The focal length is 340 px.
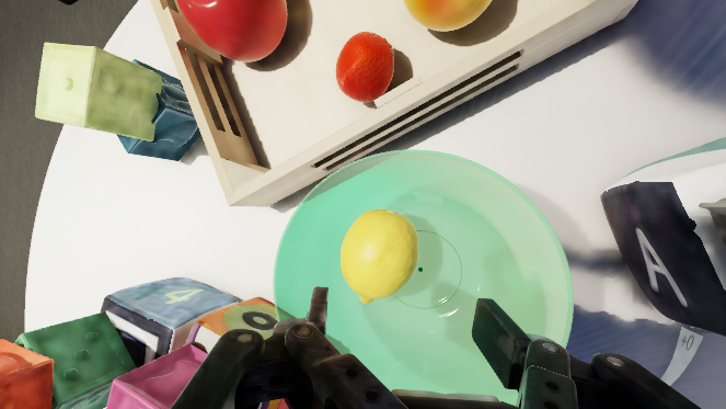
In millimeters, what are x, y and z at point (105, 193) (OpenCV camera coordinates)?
(-285, -11, 352)

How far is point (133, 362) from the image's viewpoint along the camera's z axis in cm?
23.2

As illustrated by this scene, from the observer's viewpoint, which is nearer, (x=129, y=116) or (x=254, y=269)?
(x=129, y=116)

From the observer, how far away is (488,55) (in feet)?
0.64

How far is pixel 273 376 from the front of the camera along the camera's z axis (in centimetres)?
10.4

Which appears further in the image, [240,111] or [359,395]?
[240,111]

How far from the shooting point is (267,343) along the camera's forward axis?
111mm

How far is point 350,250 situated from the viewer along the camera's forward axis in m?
0.22

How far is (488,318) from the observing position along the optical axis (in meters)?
0.15

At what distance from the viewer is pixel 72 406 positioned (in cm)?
20.1

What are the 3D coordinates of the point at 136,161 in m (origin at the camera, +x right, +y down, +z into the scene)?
(-0.239, -0.044, 0.339)

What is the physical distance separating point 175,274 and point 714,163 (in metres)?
0.38

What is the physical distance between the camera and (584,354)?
0.737 feet

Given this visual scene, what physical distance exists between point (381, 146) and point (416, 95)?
0.07 meters

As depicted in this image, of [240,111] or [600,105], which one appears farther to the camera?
[240,111]

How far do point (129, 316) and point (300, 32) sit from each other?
260mm

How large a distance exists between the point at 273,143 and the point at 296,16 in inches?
4.14
